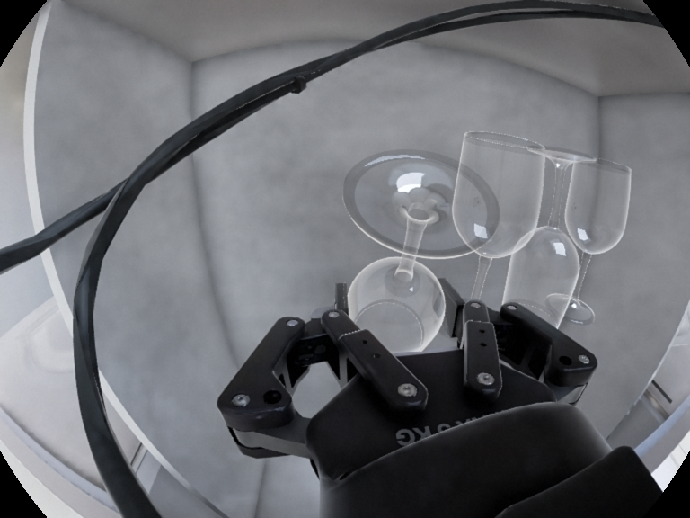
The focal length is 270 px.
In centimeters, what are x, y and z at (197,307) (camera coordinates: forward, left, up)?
(17.1, 10.5, -3.4)

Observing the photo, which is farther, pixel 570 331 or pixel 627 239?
pixel 570 331

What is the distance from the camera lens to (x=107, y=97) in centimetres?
7.3

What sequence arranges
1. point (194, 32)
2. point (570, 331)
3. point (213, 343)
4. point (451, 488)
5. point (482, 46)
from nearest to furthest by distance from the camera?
point (451, 488)
point (194, 32)
point (482, 46)
point (213, 343)
point (570, 331)

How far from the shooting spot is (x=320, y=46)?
139 mm

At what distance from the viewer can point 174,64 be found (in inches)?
4.64

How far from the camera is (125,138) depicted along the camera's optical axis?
0.303 feet

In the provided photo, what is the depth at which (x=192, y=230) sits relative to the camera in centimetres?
16.8

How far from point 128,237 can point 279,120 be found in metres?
0.12

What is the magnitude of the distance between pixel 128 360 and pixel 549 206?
30.0cm

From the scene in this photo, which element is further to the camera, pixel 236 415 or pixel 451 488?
pixel 236 415

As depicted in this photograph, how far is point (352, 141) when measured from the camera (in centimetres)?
16.3

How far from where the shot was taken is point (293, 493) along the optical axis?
22.3 centimetres

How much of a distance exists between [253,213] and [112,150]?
0.344ft

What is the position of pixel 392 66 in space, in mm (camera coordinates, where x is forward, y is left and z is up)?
(144, -31, 125)

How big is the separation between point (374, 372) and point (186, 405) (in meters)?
0.14

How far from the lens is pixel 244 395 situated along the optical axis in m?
0.07
